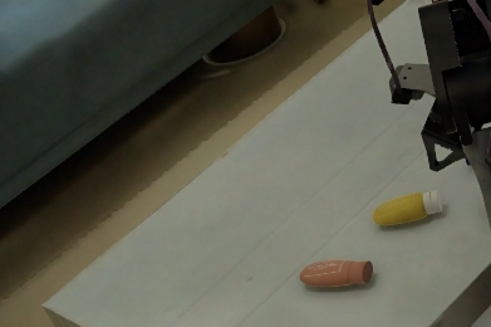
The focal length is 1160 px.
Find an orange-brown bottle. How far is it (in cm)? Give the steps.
Location: (322, 269)
Endpoints: (300, 272), (372, 272)
Size in pixels = 372 - 300 = 72 px
True size: about 10.2 cm
Distance from the camera = focal length * true size / size in pixels = 1160 * 10.2 / 72 = 164.3 cm
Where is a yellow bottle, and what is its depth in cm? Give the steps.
Location: (382, 215)
Endpoints: (372, 217), (440, 200)
Size in pixels = sqrt((440 - 372)^2 + (217 - 200)^2) = 70 px
True size: about 9.9 cm
Distance from the camera = focal length * true size / size in pixels = 1160 * 9.9 / 70 = 164.1 cm
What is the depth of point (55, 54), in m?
2.394
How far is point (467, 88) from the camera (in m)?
1.094
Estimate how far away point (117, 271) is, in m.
1.758
